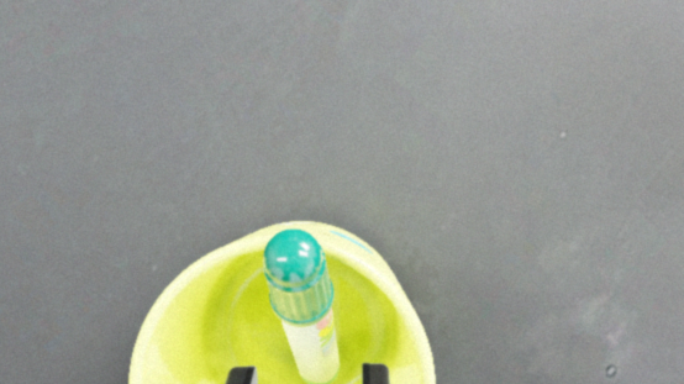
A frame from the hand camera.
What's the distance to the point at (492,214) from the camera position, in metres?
Roughly 0.279 m.

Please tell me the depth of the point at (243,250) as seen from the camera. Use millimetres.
It's about 184 mm away.

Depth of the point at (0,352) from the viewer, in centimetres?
About 28.1 cm from the camera.

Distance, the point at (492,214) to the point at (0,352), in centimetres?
21.5 cm or so.

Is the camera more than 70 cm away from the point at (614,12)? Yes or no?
no

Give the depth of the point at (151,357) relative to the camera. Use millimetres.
It's 192 mm away.

